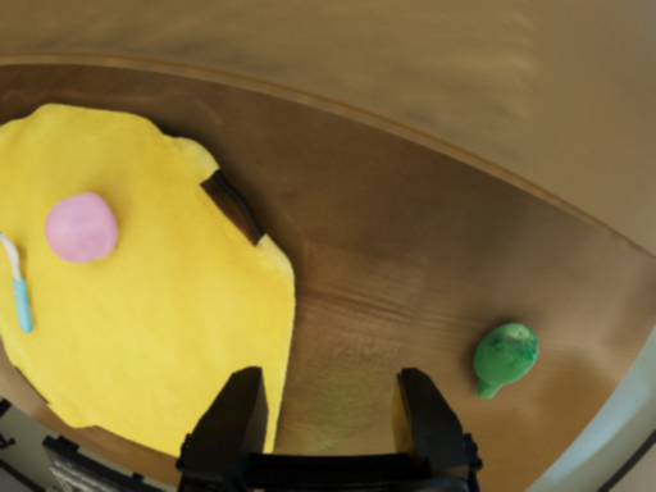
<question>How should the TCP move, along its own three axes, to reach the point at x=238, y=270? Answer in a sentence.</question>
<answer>The TCP reaches the point at x=238, y=270 after a tool-frame translation of 0.05 m to the left, 0.01 m up and 0.06 m forward.</answer>
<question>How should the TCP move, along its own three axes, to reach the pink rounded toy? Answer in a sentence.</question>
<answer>The TCP reaches the pink rounded toy after a tool-frame translation of 0.13 m to the left, 0.05 m up and 0.05 m forward.</answer>
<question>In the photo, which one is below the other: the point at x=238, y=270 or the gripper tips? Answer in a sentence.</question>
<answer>The gripper tips appear below the point at x=238, y=270 in the photo.</answer>
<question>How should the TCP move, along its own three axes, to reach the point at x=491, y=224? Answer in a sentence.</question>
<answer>The TCP reaches the point at x=491, y=224 after a tool-frame translation of 0.10 m to the right, 0.04 m up and 0.07 m forward.</answer>
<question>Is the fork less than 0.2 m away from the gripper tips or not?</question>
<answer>No.</answer>
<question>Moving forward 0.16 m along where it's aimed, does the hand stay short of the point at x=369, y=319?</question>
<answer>No.</answer>
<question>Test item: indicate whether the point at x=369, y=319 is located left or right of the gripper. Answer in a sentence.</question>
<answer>With the gripper as reference, the point at x=369, y=319 sits to the right.</answer>
